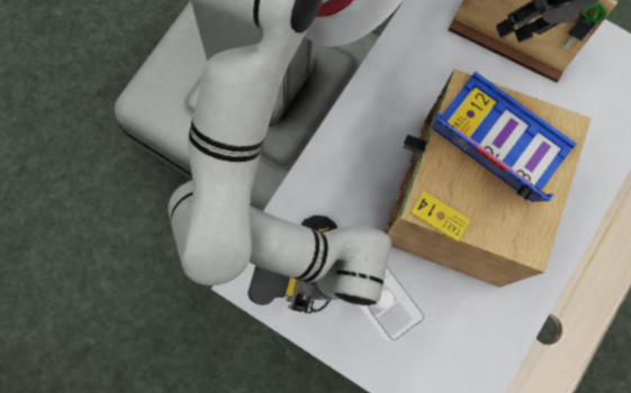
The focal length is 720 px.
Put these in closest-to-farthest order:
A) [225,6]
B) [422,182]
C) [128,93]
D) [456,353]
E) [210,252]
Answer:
1. [225,6]
2. [210,252]
3. [422,182]
4. [456,353]
5. [128,93]

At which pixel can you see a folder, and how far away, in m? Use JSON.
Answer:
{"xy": [512, 135], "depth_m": 1.036}

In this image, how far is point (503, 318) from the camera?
120.0 centimetres

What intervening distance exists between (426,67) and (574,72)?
0.872 feet

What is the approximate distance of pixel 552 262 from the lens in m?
1.224

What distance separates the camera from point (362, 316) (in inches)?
46.92

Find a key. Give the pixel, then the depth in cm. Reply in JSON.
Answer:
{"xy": [582, 32], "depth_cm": 118.0}

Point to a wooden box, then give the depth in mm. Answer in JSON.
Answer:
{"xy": [493, 236], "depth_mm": 1006}

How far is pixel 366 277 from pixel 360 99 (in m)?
0.527

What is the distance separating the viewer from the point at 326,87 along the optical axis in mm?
1575

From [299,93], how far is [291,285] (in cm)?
52.9

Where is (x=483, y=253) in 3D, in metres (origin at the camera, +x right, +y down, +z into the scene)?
(0.236, 0.080, 1.022)

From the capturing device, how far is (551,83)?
4.247 ft

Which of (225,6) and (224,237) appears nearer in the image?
(225,6)

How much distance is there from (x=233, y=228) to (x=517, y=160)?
513 mm

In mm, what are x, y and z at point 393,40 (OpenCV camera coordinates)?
(140, -281, 1301)

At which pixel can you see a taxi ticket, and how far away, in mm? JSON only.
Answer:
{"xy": [422, 210], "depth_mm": 1006}

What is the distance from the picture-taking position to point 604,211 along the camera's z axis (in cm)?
124.6

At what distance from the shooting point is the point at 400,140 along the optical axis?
4.135ft

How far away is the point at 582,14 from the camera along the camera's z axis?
1.168 metres

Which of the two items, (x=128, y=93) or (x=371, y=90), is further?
(x=128, y=93)
